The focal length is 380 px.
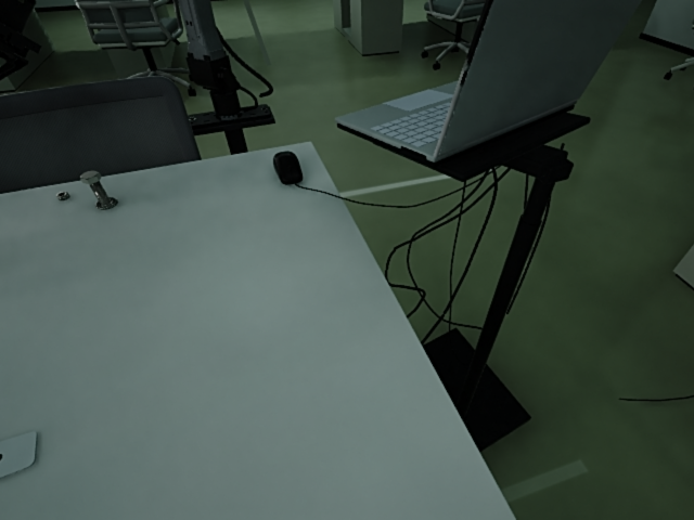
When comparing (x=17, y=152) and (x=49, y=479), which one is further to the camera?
(x=17, y=152)

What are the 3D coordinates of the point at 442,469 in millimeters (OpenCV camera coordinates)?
(99, 215, 383)

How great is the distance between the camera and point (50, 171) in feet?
2.708

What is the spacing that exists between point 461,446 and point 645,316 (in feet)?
4.587

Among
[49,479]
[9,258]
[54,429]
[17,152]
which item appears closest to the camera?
[49,479]

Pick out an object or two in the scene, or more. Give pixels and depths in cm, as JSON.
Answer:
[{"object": "laptop", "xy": [560, 44], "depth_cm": 42.9}, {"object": "black computer mouse", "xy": [287, 174], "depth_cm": 76.7}, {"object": "large silver bolt", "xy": [89, 177], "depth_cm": 70.1}]

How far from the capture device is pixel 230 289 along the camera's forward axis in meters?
0.579

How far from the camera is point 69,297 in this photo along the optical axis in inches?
23.06

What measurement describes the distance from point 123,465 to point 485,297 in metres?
1.325

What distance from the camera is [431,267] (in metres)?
1.611

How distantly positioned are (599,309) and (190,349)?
1480mm

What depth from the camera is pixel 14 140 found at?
0.784 metres

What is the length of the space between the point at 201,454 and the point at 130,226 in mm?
455

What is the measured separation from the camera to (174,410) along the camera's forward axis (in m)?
0.449

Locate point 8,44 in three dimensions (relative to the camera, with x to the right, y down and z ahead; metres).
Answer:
(-0.479, -0.306, 0.570)

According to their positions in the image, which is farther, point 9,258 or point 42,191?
point 42,191

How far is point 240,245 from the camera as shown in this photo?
65.1 cm

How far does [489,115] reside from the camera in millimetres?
456
